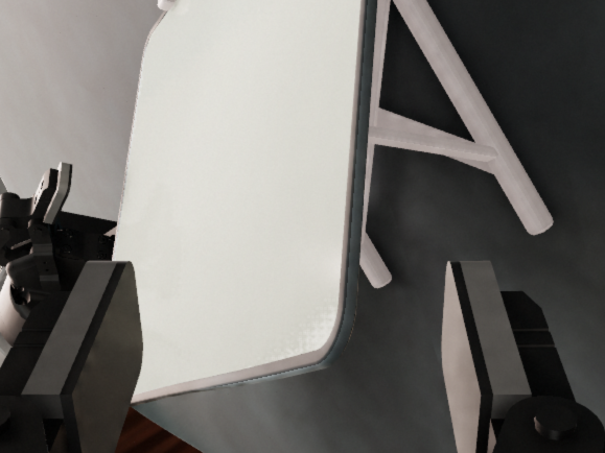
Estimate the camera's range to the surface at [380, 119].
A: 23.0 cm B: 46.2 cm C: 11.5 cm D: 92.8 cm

B

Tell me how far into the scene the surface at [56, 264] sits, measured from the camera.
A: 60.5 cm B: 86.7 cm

A

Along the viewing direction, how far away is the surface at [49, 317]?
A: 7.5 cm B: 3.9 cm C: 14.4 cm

C

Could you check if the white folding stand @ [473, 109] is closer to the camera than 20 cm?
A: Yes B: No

B

